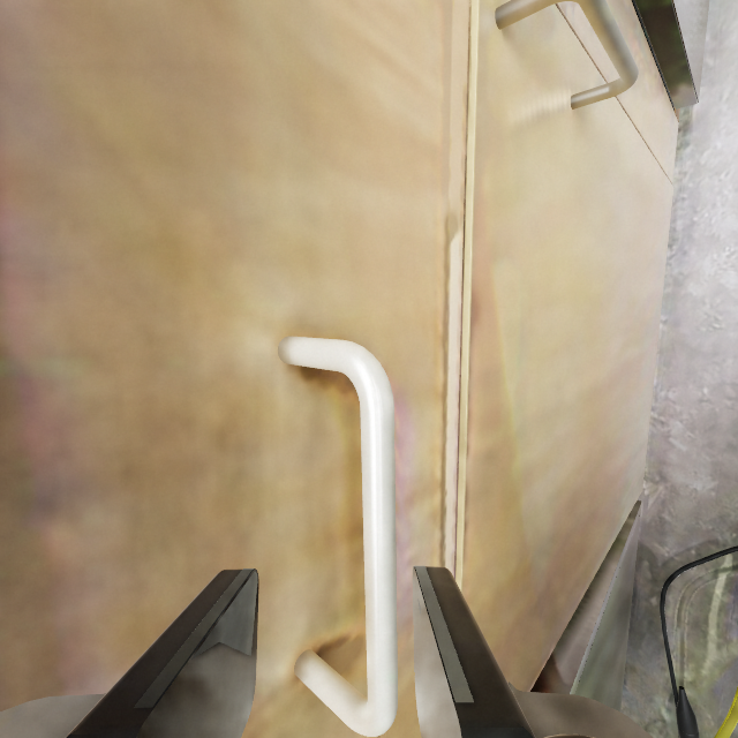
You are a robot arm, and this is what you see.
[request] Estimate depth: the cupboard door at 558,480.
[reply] 12.1 inches
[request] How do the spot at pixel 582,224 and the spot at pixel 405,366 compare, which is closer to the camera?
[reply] The spot at pixel 405,366
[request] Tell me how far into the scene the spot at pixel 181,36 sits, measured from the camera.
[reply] 3.4 inches
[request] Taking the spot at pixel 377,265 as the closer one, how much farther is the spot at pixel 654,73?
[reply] 10.9 inches
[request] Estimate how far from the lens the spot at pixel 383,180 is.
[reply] 5.3 inches
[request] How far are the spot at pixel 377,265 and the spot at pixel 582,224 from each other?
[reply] 8.8 inches
